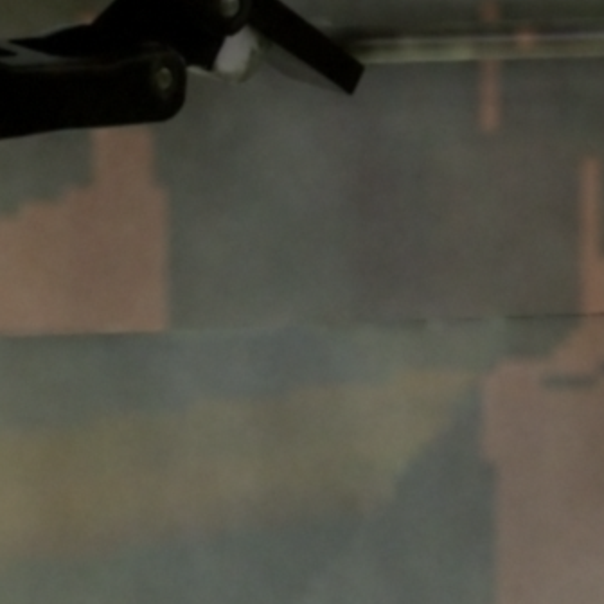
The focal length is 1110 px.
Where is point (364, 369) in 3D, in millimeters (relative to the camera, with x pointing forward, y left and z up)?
(297, -17, -18)

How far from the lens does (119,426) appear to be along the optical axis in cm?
30.8

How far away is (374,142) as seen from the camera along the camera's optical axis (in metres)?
0.274

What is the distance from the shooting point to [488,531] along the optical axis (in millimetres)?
311

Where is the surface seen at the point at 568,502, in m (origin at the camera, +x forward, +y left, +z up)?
(0.307, -0.073, -0.054)

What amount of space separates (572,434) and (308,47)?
0.454ft

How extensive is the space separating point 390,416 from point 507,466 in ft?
0.115

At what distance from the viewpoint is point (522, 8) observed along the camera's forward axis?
26.0 cm

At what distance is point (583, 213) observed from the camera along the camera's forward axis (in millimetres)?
277

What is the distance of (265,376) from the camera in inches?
11.80

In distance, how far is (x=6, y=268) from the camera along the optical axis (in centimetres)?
29.2

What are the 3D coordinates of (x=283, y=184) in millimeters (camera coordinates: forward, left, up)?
(280, 5, 30)

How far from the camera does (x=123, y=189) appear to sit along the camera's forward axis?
0.928 feet

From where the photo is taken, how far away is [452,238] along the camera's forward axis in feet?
0.924
